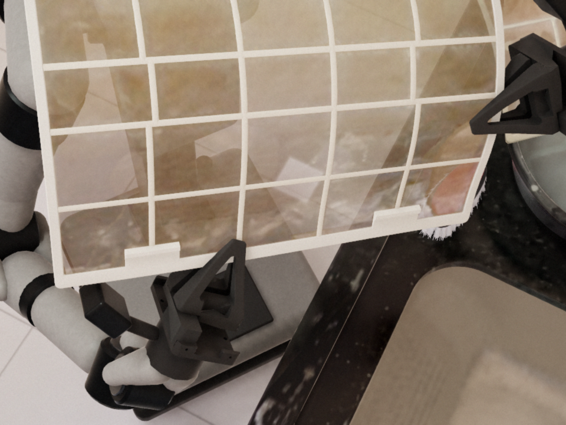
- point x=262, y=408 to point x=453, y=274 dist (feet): 1
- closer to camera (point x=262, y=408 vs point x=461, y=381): point x=262, y=408
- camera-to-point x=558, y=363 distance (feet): 4
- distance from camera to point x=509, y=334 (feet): 4
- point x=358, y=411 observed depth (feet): 4
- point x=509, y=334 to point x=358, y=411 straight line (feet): 1
